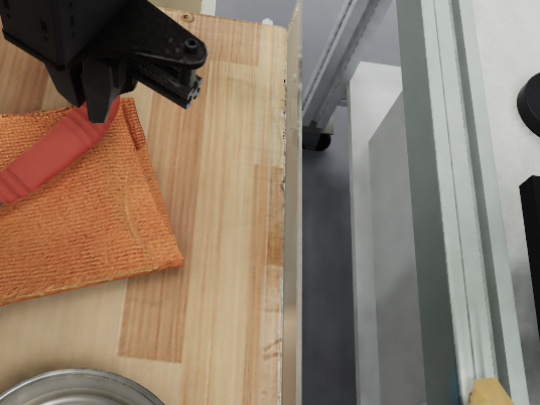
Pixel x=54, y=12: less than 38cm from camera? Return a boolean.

true

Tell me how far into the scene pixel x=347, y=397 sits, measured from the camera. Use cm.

83.4cm

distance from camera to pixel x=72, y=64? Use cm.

22.2cm

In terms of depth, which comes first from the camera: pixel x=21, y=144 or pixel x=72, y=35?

pixel x=72, y=35

